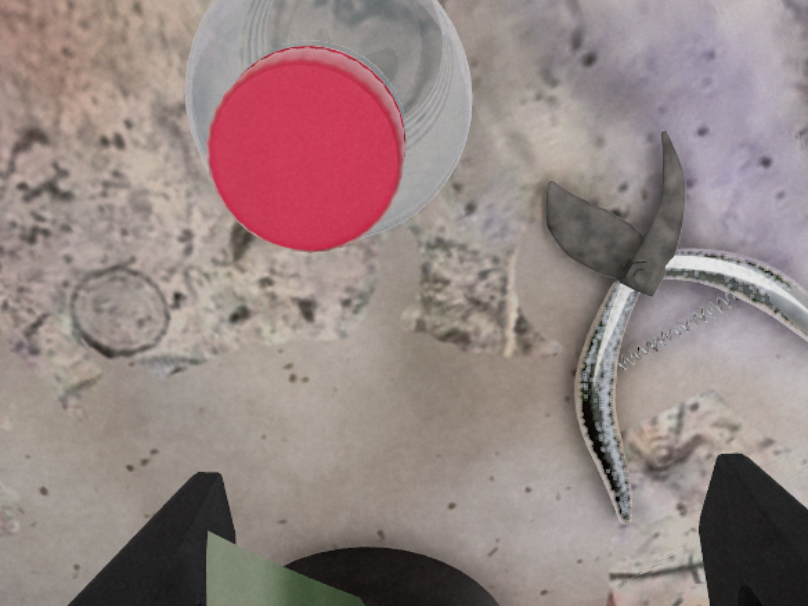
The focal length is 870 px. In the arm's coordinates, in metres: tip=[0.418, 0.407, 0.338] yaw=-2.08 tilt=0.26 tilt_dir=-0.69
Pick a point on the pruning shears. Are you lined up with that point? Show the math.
Pruning shears: pixel (632, 256)
Where the gripper would land: (419, 128)
Offset right in the picture ≈ 0.084 m
Offset up in the picture ≈ -0.049 m
Picture right, in the arm's axes = (cos(yaw), sin(yaw)) = (cos(-2.08), sin(-2.08)) = (-0.487, -0.873)
Picture up, in the arm's axes = (-sin(yaw), cos(yaw)) = (0.873, -0.487)
Move = offset right × picture right + offset up × picture up = 0.084 × (-0.487, -0.873) + (-0.049) × (0.873, -0.487) = (-0.084, -0.049) m
New position = tip + move = (0.418, 0.407) + (-0.084, -0.049) = (0.334, 0.358) m
Length of the move = √((-0.084)² + (-0.049)²) = 0.097 m
Lined up (within 0.02 m)? 0.097 ≥ 0.02, so no
